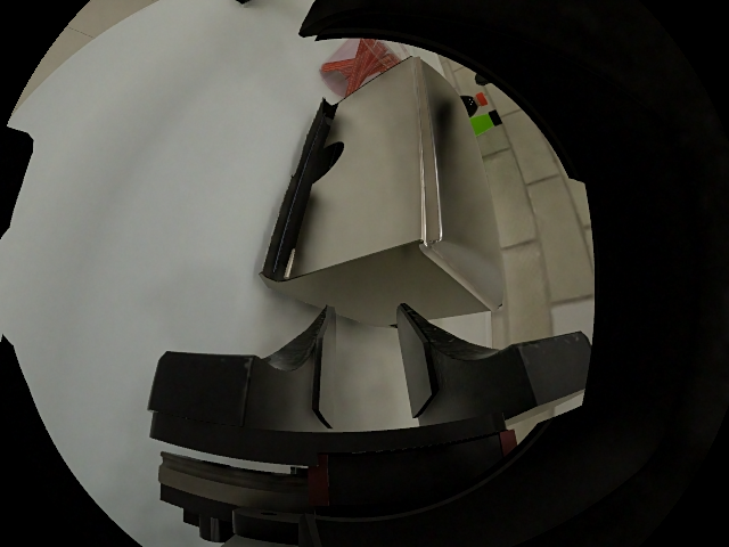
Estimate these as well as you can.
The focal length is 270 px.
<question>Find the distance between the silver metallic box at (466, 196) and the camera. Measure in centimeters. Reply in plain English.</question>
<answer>The depth of the silver metallic box at (466, 196) is 15 centimeters.</answer>
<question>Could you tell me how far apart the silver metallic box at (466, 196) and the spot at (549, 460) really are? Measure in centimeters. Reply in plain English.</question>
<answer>A string stretched from the silver metallic box at (466, 196) to the spot at (549, 460) would measure 16 centimeters.</answer>
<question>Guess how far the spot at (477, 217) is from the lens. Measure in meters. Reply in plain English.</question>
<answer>The camera is separated from the spot at (477, 217) by 0.15 meters.</answer>
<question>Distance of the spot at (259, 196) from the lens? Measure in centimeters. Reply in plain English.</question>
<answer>The spot at (259, 196) has a depth from the camera of 23 centimeters.</answer>
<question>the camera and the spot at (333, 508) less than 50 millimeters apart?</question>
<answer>Yes</answer>
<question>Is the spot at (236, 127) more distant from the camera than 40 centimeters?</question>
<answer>No</answer>
